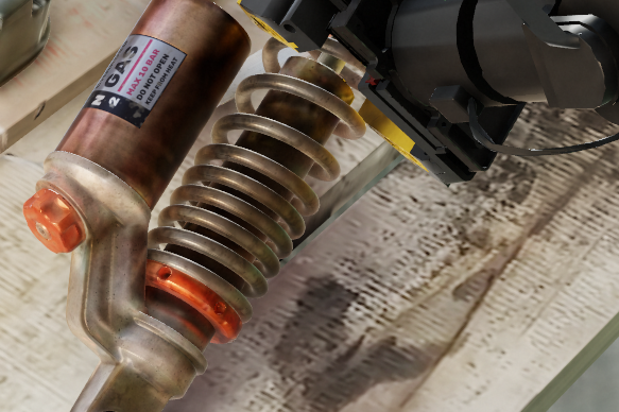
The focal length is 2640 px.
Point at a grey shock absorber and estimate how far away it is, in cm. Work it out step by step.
Position in the image: (117, 284)
Edges: (62, 138), (279, 271)
Size in the image = √((279 − 62)² + (271 − 138)²) = 255 px
Physical size ≈ 11.3 cm
Depth = focal length × physical size ÷ size in the image = 2640 × 11.3 ÷ 255 = 117.0 cm
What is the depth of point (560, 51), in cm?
99.3
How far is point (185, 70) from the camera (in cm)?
113.9
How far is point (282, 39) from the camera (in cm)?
115.7
